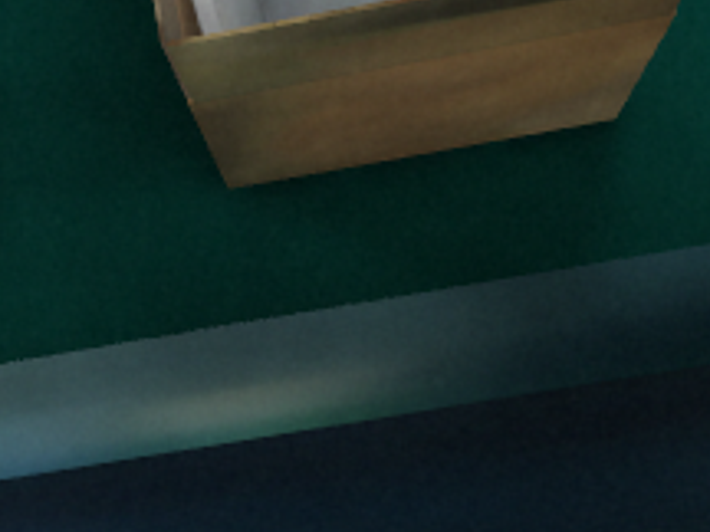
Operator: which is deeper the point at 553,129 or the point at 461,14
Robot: point at 553,129
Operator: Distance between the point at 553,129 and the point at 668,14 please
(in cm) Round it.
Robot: 19
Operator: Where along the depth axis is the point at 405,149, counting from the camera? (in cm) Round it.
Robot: 90
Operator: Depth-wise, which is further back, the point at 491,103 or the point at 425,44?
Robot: point at 491,103
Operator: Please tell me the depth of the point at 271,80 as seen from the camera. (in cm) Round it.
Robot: 72
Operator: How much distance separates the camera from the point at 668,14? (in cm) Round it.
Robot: 73
